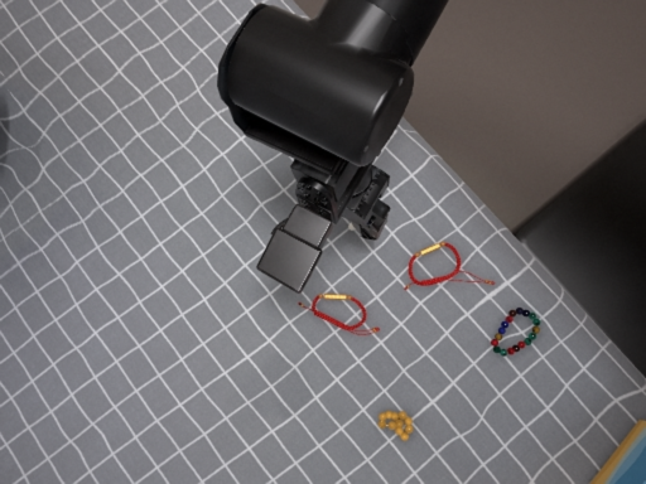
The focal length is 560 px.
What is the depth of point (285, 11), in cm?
38.7
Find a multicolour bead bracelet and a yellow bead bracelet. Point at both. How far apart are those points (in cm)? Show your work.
Multicolour bead bracelet: pixel (514, 348), depth ≈ 75.0 cm
Yellow bead bracelet: pixel (403, 415), depth ≈ 74.5 cm
Offset in the image plane ≈ 17.3 cm
Depth offset = 75.0 - 74.5 = 0.5 cm
Straight-line distance = sqrt(offset in the image plane^2 + depth offset^2) = sqrt(17.3^2 + 0.5^2) = 17.3 cm
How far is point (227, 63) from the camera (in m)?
0.38
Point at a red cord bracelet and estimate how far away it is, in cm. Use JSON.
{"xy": [424, 282], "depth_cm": 78.0}
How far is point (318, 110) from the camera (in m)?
0.37
